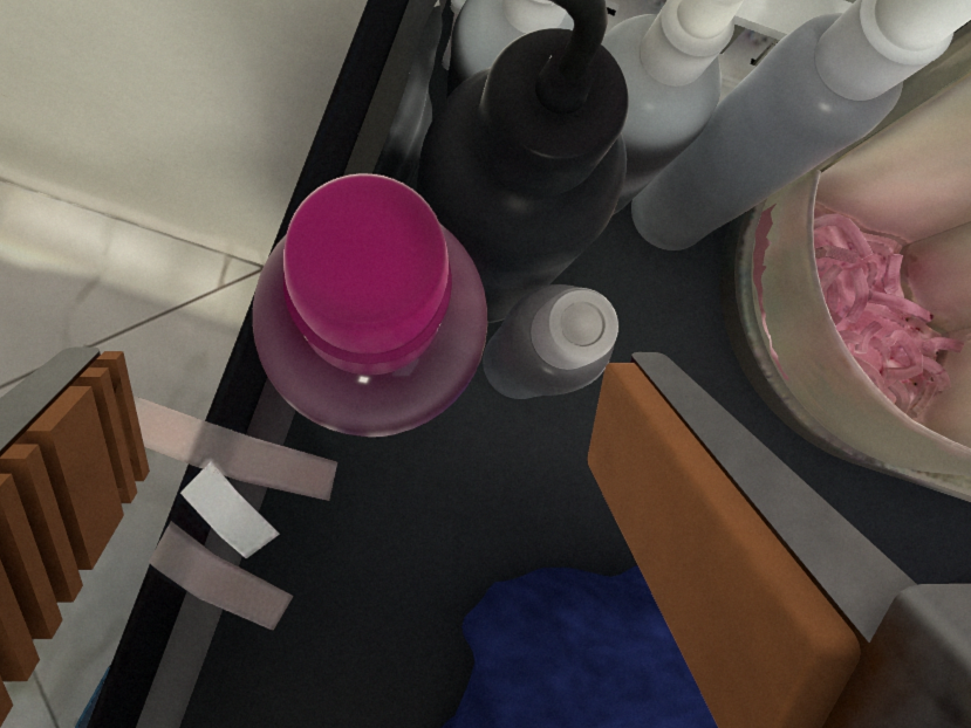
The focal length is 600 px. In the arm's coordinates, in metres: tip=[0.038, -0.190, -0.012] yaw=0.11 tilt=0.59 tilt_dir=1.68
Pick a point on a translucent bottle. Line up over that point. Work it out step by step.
Translucent bottle: at (778, 148)
Where the gripper would land: (377, 425)
Offset right in the image ≈ 0.112 m
Offset up in the image ≈ 0.080 m
Image right, in the arm's axes = (cos(yaw), sin(yaw)) = (cos(0.11), sin(0.11)) = (0.994, 0.110)
Image up, in the arm's axes = (-sin(yaw), cos(yaw)) = (-0.110, 0.994)
Move = offset right · image right + offset up · image up = 0.112 · (0.994, 0.110) + 0.080 · (-0.110, 0.994) = (0.103, 0.092) m
Target = tip + move = (0.038, -0.190) + (0.103, 0.092) = (0.141, -0.098) m
Distance to move = √(0.103² + 0.092²) = 0.138 m
Lined up to begin with (within 0.02 m)? 0.138 ≥ 0.02, so no
